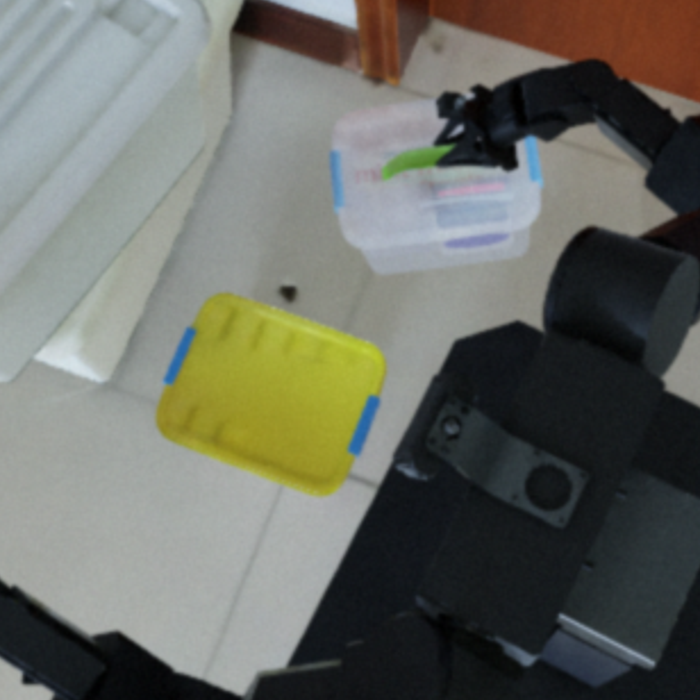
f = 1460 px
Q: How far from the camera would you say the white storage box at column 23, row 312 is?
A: approximately 1.67 meters
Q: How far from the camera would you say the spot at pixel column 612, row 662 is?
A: approximately 1.49 meters
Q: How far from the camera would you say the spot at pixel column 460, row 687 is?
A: approximately 1.20 meters
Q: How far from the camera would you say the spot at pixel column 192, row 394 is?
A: approximately 1.99 meters
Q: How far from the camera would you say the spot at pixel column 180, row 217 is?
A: approximately 2.19 meters
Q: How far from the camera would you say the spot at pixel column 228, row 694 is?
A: approximately 1.50 meters
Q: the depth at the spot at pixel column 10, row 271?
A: approximately 1.50 meters
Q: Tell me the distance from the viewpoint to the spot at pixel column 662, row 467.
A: approximately 1.85 meters
